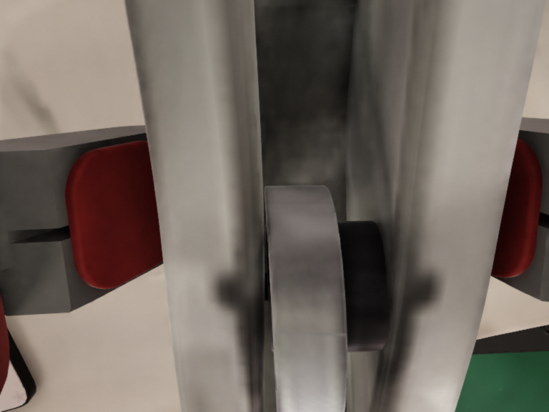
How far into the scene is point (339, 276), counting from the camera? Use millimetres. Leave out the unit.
80
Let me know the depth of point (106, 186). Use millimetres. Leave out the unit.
105
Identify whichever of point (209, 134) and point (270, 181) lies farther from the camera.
point (270, 181)
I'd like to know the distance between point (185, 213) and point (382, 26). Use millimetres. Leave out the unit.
48
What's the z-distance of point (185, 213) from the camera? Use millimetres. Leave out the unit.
80
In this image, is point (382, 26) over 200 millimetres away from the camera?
no
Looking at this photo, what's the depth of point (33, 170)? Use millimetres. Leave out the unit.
95
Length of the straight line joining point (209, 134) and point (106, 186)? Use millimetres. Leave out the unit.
41
